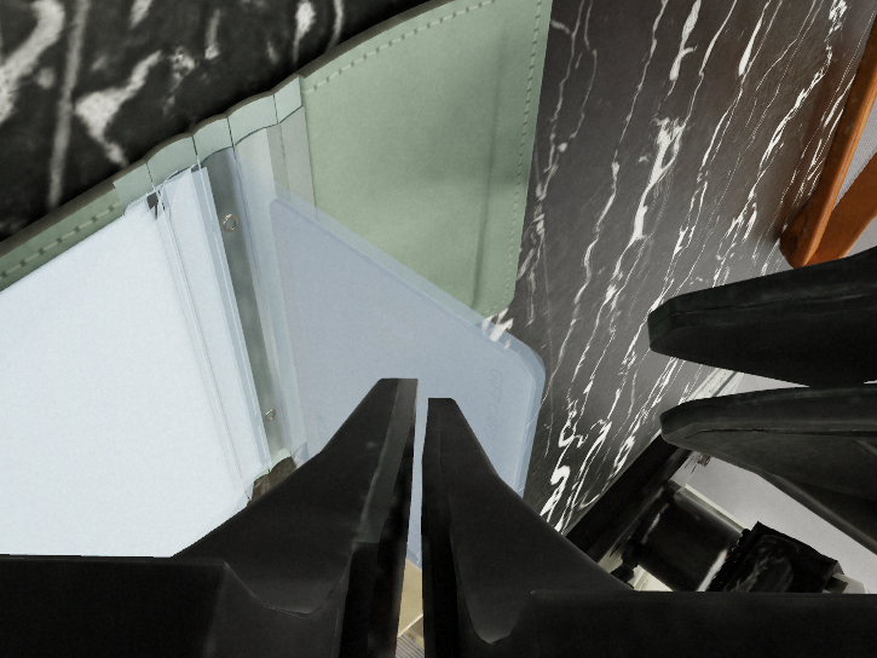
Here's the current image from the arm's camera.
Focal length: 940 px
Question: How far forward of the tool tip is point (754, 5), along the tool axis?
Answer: Point (754, 5): 21.6 cm.

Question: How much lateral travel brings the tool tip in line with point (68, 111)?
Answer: It comes to 4.7 cm to the left.

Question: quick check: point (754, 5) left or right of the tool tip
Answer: Pretty sure it's right.

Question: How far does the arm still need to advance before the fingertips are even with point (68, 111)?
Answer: Roughly 2.1 cm.

